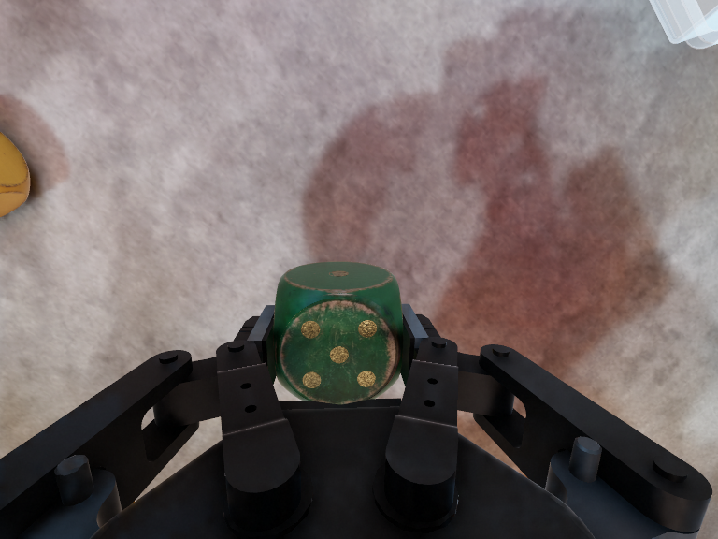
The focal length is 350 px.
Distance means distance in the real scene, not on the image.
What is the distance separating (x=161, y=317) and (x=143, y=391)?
0.154 meters

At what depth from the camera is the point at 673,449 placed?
28.0 cm

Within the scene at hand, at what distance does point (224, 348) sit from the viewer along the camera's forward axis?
0.363 feet

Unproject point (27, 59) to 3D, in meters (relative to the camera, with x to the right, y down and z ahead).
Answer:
(-0.173, -0.110, 0.184)

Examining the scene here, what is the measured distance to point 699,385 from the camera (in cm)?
26.6

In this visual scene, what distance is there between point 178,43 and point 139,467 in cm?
20.0

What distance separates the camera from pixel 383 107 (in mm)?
201

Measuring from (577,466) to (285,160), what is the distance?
0.190 meters

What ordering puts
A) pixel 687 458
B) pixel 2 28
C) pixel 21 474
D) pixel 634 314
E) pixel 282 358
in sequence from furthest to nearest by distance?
pixel 687 458 > pixel 634 314 > pixel 2 28 > pixel 282 358 > pixel 21 474

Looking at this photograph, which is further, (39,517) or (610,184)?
(610,184)

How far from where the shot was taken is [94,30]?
0.598 ft

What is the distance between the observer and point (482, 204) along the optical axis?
21.9cm

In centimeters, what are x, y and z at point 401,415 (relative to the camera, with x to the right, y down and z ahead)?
(0.9, 3.0, 7.3)

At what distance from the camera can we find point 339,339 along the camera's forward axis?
130mm

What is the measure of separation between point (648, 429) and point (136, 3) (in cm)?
43.9

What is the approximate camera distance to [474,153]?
21.1 cm

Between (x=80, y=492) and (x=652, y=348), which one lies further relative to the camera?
(x=652, y=348)

